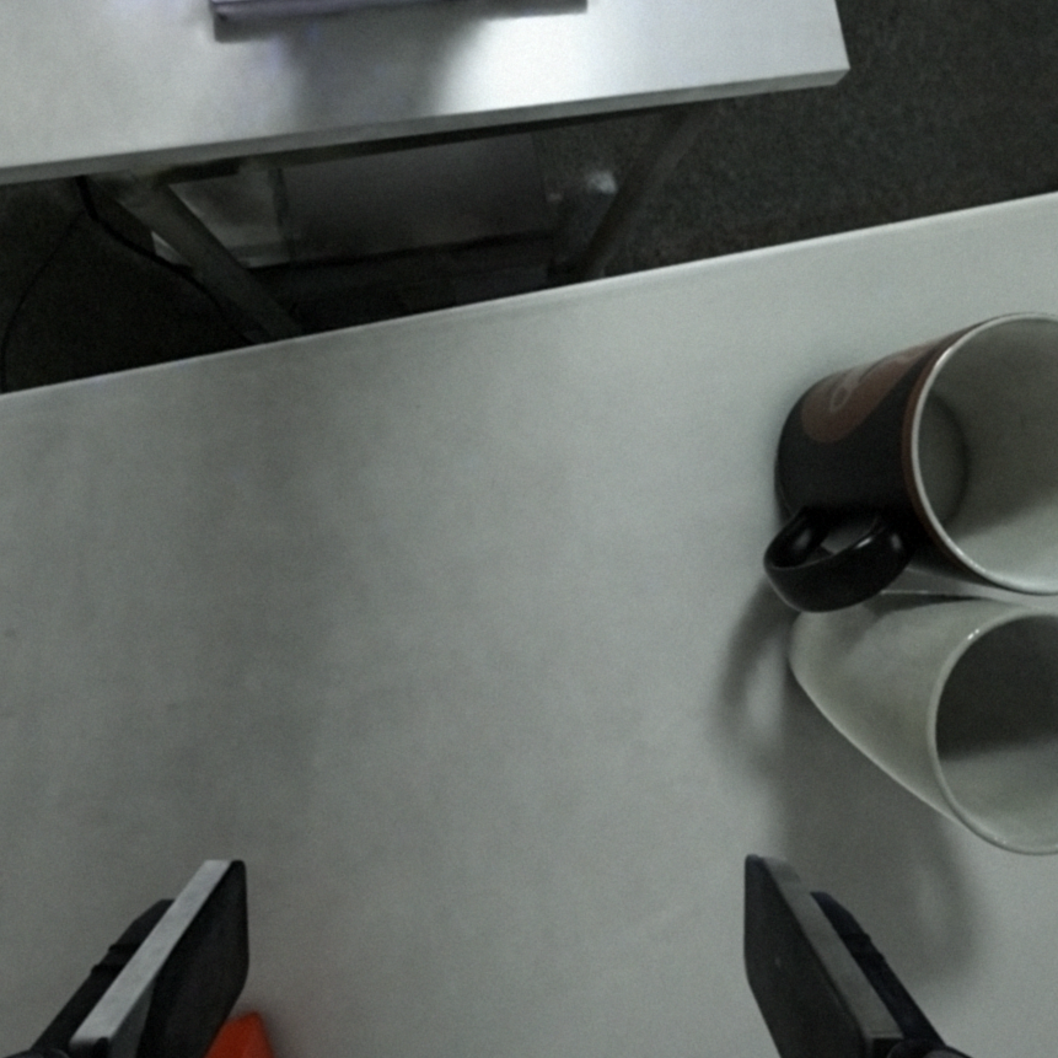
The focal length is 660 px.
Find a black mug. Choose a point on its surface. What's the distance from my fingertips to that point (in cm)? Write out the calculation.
Where the fingertips would meet: at (501, 860), depth: about 12.8 cm
Black mug: at (1045, 473), depth: about 25.5 cm
Forward = object depth - fingertip depth = 25.5 - 12.8 = 12.7 cm
Right of the fingertips: about 20.4 cm
Down from the fingertips: about -7.0 cm
Straight-line distance = sqrt(forward^2 + right^2 + down^2) = sqrt(12.7^2 + 20.4^2 + (-7.0)^2) = 25.0 cm
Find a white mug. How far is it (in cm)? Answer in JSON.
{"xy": [1052, 758], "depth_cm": 21.8}
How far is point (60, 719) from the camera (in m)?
0.256
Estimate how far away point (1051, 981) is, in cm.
29.7
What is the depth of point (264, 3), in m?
0.416
